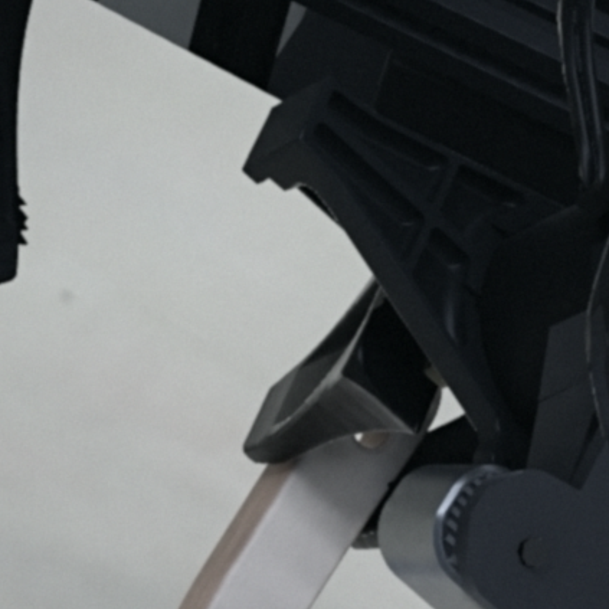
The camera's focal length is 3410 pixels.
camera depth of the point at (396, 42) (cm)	115.7
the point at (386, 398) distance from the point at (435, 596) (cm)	7.0
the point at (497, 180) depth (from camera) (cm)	73.7
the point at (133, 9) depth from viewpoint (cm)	211.0
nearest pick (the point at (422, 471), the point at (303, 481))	point at (422, 471)
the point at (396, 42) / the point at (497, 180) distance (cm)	42.5
